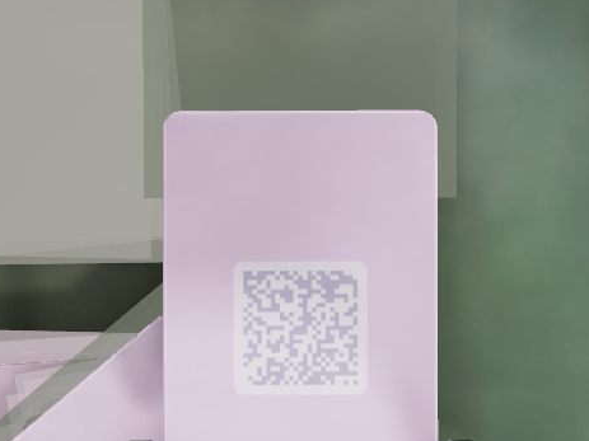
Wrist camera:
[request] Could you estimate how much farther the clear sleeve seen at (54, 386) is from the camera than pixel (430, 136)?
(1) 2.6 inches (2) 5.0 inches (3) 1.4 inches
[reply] (3)
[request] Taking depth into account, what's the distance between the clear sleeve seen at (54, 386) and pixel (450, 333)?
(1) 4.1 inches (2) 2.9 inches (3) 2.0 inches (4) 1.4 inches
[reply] (1)
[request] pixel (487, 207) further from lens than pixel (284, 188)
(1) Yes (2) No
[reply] (1)
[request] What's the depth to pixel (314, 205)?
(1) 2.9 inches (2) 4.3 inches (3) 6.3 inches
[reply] (3)
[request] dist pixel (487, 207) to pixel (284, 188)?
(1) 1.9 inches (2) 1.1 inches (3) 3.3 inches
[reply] (3)
